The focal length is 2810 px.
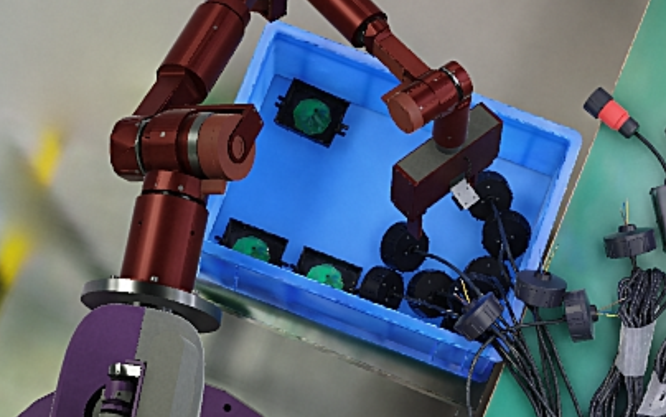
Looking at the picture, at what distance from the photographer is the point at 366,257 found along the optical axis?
13.294ft

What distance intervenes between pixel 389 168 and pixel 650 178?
39.6 cm

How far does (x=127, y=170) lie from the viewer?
3.546 m

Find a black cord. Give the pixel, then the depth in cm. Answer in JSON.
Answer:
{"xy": [551, 294], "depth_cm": 381.0}

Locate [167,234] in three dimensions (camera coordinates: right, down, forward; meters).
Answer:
(-0.203, 0.032, 3.455)

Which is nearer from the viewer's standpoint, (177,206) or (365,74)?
(177,206)

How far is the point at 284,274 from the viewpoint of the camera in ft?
12.689

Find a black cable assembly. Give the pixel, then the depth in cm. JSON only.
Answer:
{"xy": [635, 343], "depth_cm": 381.0}

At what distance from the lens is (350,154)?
4095 mm

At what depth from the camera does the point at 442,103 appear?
3559mm

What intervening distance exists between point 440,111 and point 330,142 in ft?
1.722

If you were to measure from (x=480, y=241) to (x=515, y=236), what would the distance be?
6.7 centimetres

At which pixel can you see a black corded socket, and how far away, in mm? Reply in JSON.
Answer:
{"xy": [388, 287], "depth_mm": 3989}

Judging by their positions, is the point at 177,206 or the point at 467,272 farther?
the point at 467,272

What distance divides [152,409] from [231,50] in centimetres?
66.7

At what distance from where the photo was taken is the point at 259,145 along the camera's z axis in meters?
4.092

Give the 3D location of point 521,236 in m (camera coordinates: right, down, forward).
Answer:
(0.270, 0.040, 4.021)

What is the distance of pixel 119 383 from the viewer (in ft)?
10.526

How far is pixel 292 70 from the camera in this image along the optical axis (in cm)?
408.6

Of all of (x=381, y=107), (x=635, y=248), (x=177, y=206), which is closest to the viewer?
(x=177, y=206)
